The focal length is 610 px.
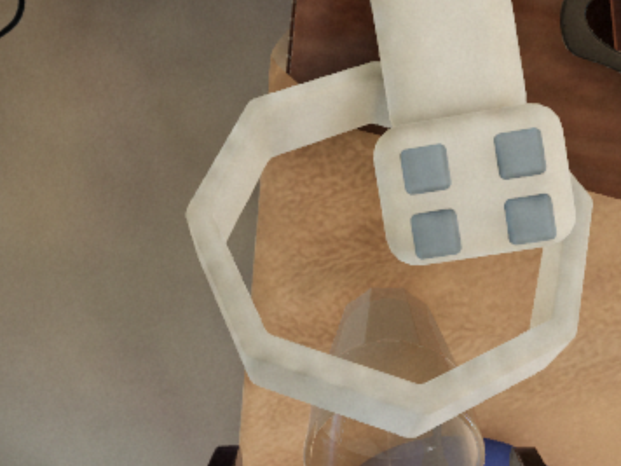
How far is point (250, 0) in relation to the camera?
91.0cm

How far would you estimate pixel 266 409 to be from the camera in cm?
25.1

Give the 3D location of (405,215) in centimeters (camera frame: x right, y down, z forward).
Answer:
(2.1, -0.4, 13.1)

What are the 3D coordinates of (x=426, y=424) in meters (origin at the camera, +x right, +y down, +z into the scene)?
(0.023, 0.038, 0.122)

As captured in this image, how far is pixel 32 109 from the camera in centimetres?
102.1

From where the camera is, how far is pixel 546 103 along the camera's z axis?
184 mm

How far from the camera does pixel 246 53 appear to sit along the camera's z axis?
947mm

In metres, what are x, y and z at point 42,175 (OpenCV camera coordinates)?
(-0.454, -0.099, 1.078)

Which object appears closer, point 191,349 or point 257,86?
point 257,86

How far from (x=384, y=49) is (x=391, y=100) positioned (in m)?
0.012

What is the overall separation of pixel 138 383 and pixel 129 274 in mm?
262

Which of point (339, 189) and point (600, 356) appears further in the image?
point (600, 356)

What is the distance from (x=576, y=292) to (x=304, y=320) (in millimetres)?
120

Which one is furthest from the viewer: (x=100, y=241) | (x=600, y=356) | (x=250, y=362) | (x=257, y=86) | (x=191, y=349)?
(x=191, y=349)

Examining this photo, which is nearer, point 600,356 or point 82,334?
point 600,356

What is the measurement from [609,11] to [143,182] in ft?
3.190

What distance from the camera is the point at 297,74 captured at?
18.6cm

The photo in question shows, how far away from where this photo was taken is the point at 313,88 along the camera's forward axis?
0.509 feet

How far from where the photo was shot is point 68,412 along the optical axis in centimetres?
134.3

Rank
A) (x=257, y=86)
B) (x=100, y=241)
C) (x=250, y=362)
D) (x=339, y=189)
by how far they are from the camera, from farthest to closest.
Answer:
(x=100, y=241), (x=257, y=86), (x=339, y=189), (x=250, y=362)

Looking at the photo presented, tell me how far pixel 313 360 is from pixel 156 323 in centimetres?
114.4

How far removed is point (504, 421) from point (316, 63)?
0.161m

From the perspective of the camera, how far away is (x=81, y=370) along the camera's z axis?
1.284 metres
